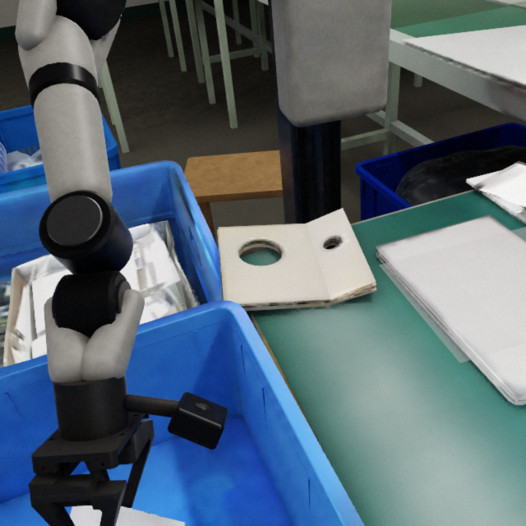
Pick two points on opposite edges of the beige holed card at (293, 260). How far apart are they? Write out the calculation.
Physical size ≈ 16.9 cm
Edges: (221, 271), (361, 250)
Apparent size = √((361 - 221)² + (271 - 250)²) = 142 px
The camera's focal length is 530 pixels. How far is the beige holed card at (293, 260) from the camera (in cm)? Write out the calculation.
Depth = focal length × physical size / apparent size = 530 × 16.9 / 142 = 63.1 cm
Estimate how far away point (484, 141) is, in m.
1.721
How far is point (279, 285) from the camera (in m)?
0.611
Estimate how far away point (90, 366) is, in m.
0.419
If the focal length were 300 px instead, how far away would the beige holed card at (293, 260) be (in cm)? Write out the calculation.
Depth = focal length × physical size / apparent size = 300 × 16.9 / 142 = 35.7 cm
